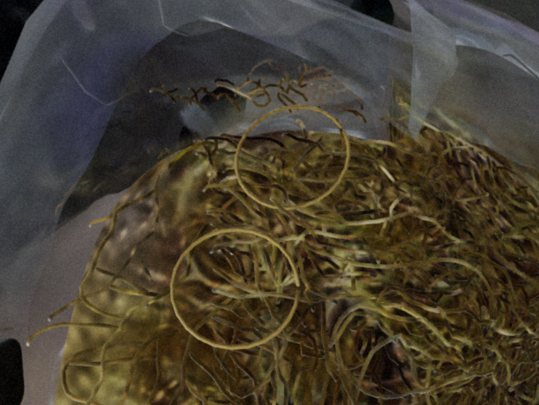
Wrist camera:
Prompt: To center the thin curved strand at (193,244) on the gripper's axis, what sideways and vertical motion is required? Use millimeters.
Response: left: 27 mm, up: 9 mm

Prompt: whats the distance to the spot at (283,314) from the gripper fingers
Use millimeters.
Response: about 41 mm

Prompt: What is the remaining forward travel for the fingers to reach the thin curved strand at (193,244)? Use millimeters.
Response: about 46 mm

